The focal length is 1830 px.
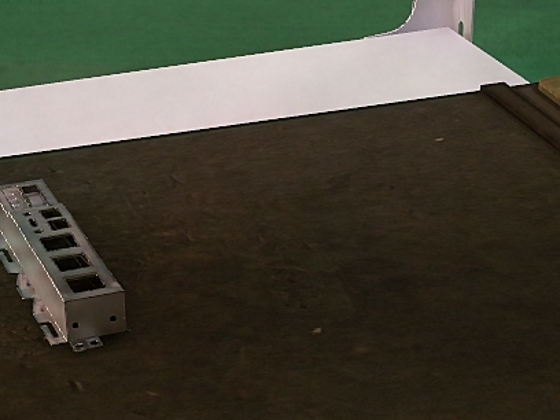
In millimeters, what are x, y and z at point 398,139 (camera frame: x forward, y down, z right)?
(949, -37, 61)

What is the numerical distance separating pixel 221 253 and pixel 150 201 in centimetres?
6.4

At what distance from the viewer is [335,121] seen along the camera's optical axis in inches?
38.16

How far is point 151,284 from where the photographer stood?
31.78 inches

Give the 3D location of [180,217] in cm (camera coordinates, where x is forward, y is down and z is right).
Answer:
(86.7, 0.4, -4.7)

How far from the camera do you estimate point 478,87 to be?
1345 mm

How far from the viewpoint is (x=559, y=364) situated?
2.458ft

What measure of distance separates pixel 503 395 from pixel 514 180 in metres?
0.201

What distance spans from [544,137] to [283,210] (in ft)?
0.519

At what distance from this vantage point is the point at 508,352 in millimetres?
758

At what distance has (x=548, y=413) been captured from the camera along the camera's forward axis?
71.6 cm

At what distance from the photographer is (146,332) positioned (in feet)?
2.525

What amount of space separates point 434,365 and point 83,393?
0.144 m

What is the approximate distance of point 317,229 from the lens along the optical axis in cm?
85.6

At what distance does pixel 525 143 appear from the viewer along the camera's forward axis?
94.6 cm

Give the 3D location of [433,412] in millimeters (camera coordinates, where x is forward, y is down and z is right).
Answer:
(716, 79, 60)
